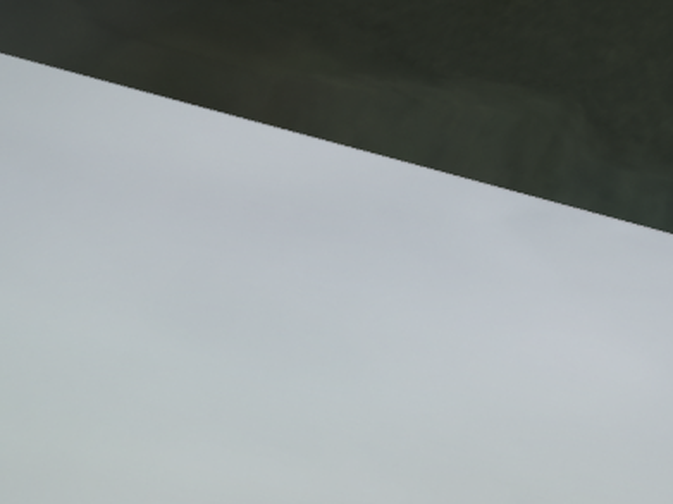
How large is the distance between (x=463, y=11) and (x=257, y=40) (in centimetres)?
23.2

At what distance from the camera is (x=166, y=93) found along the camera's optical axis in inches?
93.26

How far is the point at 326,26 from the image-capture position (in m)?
2.452

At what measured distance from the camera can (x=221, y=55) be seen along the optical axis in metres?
2.418

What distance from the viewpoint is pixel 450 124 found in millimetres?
2303

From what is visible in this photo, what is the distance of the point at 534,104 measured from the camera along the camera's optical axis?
2.324 m

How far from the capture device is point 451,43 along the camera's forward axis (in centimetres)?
241.5

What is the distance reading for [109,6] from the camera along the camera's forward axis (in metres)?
2.503

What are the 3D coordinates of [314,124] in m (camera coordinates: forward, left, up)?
(2.314, 0.023, 0.132)

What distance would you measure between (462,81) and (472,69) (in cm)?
2.4

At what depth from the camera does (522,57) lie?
7.839ft

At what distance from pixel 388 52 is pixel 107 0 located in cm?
33.6

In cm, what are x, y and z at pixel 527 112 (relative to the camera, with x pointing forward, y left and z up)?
(231.3, -19.9, 14.5)

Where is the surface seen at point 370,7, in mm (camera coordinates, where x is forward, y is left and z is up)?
(2476, -38, 272)

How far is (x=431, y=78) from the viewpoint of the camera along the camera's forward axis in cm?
236.8
